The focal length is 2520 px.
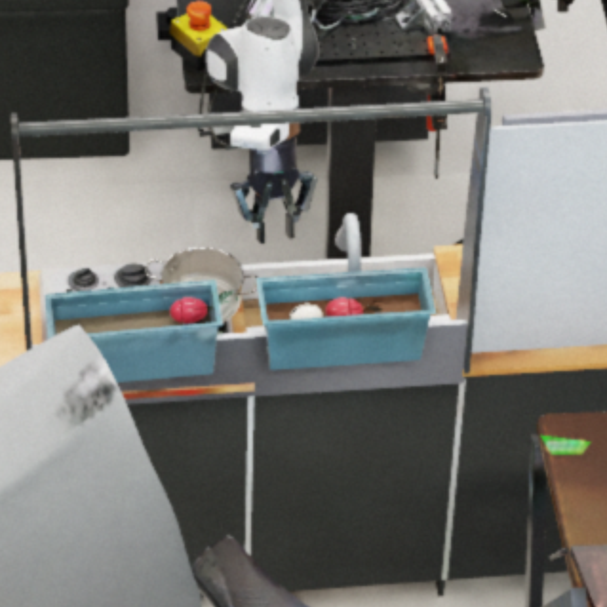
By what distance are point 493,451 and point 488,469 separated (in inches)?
1.60

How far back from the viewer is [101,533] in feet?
11.02

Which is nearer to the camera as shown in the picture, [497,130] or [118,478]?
[118,478]

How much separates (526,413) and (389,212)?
1113 millimetres

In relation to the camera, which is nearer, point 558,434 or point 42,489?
point 42,489

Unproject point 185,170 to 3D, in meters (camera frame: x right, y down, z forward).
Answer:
(-0.241, -0.272, 5.141)

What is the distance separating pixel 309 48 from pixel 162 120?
467 mm

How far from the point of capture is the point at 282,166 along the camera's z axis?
12.820 ft

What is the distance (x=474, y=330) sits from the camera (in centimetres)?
391.7

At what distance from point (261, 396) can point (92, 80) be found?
1.29m

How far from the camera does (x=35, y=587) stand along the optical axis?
3305 mm

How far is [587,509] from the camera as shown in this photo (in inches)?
138.74

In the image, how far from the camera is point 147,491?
3.37m

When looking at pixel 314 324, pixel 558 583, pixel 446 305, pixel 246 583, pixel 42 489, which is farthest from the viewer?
pixel 558 583

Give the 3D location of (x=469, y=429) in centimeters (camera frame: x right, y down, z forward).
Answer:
(26.5, 20.1, 403.6)

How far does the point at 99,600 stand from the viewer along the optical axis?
11.177ft

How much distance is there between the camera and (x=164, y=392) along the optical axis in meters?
3.88
